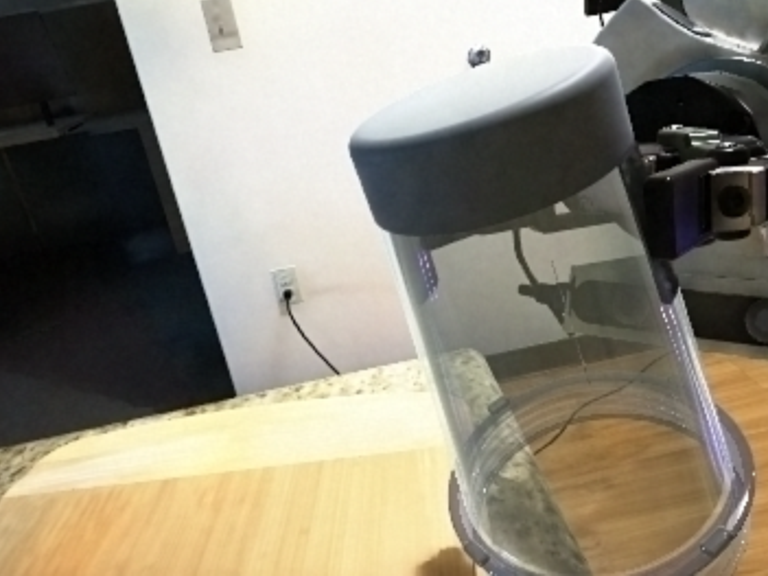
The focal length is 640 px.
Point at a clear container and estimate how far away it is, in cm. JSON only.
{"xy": [510, 336], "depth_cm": 16.2}
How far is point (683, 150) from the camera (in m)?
0.212
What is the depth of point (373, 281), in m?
1.787
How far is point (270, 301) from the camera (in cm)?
176.4
